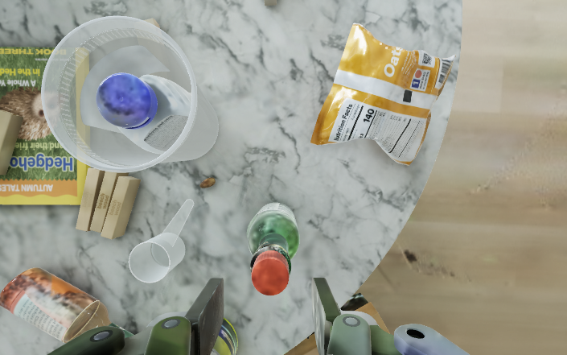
From the viewpoint of this photo, the green bottle located at [272, 231] is 22.3 cm away.
Looking through the camera, the snack packet located at [404, 87] is about 25.7 cm away.
Judging by eye, the point at [507, 280] is 109.5 cm from the camera.
Between the white measuring scoop located at [145, 259] and the point at [507, 333], the nearer to the camera turns out to be the white measuring scoop located at [145, 259].
